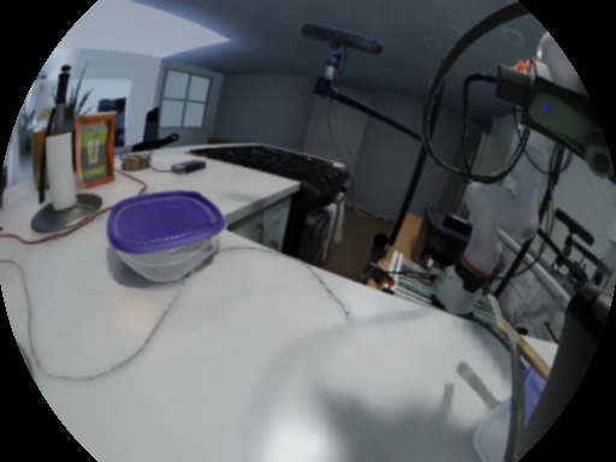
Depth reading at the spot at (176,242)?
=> 208mm
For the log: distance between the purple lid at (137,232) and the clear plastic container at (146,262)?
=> 50mm
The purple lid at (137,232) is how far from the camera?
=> 208mm
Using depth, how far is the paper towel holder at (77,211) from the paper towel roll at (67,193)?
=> 51mm
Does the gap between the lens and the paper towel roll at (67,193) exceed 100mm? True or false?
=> True
